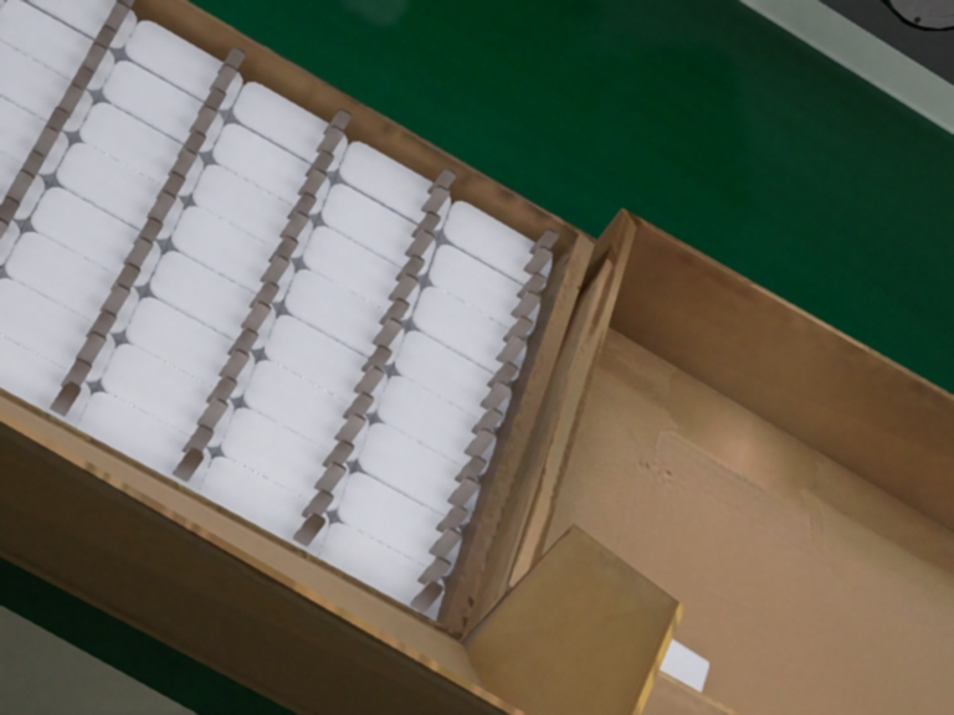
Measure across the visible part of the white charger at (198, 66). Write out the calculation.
Physical size ~ 5.0 cm
Opposite edges: (131, 33), (240, 88)
Size in the image = sqrt((240 - 131)**2 + (88 - 33)**2) = 122 px
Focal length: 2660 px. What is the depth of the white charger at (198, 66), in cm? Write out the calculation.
Depth = focal length * physical size / size in the image = 2660 * 5.0 / 122 = 109.0 cm
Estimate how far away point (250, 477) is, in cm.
97.6
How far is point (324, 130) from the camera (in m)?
1.119
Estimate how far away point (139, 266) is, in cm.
101.2
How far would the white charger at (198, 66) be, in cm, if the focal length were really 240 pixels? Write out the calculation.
Depth = focal length * physical size / size in the image = 240 * 5.0 / 122 = 9.8 cm
